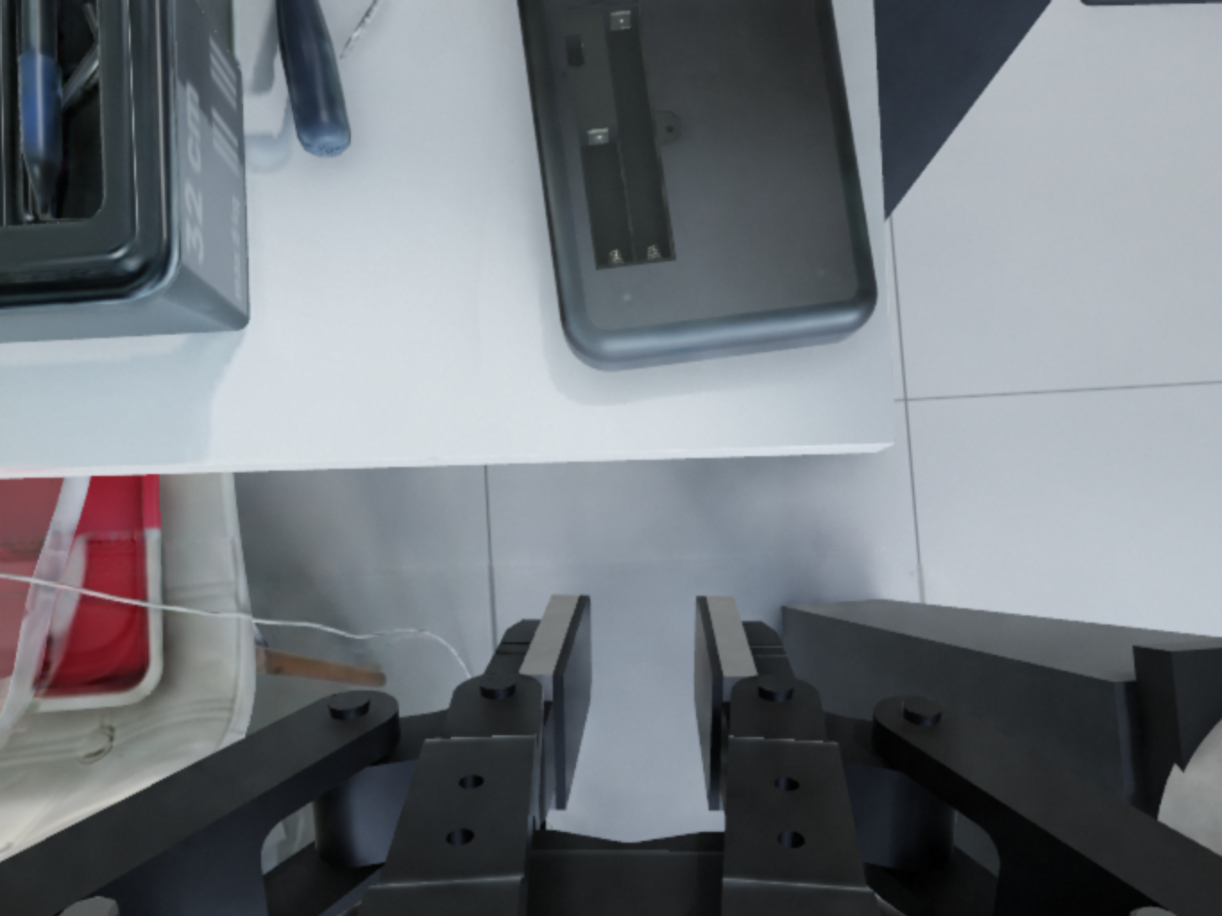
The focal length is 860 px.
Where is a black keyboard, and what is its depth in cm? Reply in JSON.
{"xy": [730, 110], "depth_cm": 34.8}
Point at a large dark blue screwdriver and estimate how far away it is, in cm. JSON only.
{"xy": [310, 50], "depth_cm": 35.3}
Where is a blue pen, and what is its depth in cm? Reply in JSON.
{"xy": [34, 42], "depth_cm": 27.1}
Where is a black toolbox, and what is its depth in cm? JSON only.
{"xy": [204, 226], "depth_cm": 32.0}
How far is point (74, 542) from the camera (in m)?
0.68
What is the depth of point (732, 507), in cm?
117.4
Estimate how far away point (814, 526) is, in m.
1.18
